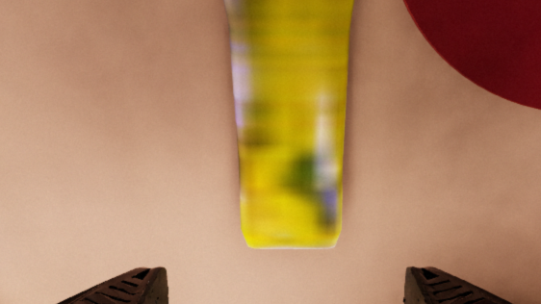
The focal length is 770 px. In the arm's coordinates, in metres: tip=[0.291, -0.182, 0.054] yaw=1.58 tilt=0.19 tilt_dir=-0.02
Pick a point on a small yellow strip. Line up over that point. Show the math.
Small yellow strip: pixel (270, 26)
Going straight down, the gripper lands at: (287, 220)
Error right in the picture: about -0.003 m
Error up in the picture: about 0.047 m
Picture right, in the arm's axes = (cos(yaw), sin(yaw)) = (cos(1.58), sin(1.58)) = (-0.009, 1.000)
Picture up, in the arm's axes = (-sin(yaw), cos(yaw)) = (-1.000, -0.009)
Move = error right * picture right + error up * picture up = -0.003 * (-0.009, 1.000) + 0.047 * (-1.000, -0.009) = (-0.047, -0.003) m
Goal = tip + move = (0.291, -0.182) + (-0.047, -0.003) = (0.244, -0.185) m
Length of the move = sqrt((-0.047)^2 + (-0.003)^2) = 0.047 m
Lined up before moving (within 0.02 m)? 0.047 >= 0.02, so no
